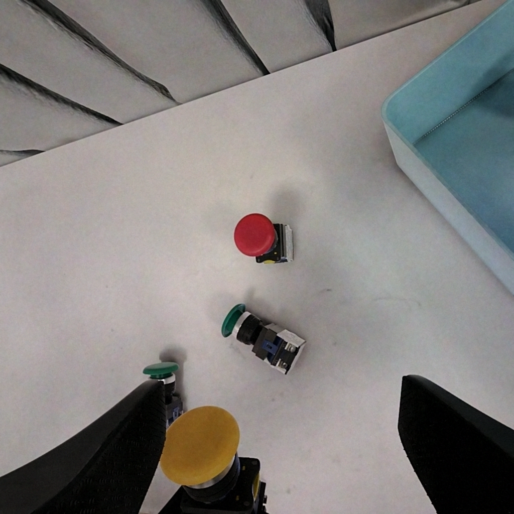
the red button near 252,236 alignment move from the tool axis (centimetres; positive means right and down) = (-1.5, -1.9)
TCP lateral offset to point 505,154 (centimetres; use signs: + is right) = 20.1
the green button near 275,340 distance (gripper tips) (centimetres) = 22.0
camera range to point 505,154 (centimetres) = 30.5
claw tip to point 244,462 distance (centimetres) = 9.3
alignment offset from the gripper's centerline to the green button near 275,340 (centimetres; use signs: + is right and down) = (0.6, 8.1)
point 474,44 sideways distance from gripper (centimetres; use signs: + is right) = 14.0
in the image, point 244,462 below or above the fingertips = below
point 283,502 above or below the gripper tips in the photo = below
